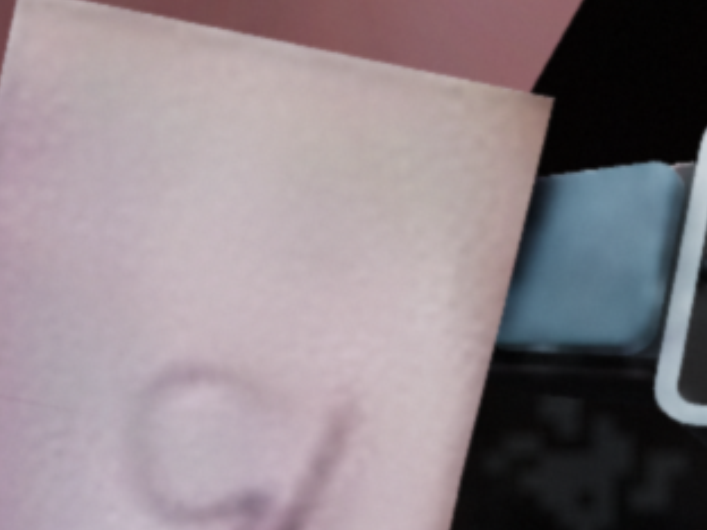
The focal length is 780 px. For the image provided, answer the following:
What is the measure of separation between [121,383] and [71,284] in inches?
0.51

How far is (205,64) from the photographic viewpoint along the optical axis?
0.288 feet

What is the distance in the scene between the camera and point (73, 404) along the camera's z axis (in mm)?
84

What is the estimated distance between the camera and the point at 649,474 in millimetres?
599

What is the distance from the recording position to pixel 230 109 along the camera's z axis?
0.088 metres

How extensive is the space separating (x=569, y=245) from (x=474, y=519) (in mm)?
512

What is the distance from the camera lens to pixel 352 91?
0.092 metres

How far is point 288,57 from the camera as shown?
9.0 centimetres

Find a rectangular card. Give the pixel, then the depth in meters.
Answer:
[254, 284], 0.089 meters

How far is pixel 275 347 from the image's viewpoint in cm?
9.0

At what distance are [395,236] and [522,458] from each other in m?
0.517

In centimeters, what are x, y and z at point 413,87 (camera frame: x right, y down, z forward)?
(0.6, -2.0, 9.4)

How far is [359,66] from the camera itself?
0.092m

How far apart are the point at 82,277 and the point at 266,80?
0.098 feet

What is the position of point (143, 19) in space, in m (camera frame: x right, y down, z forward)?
(-0.023, -0.027, 0.086)
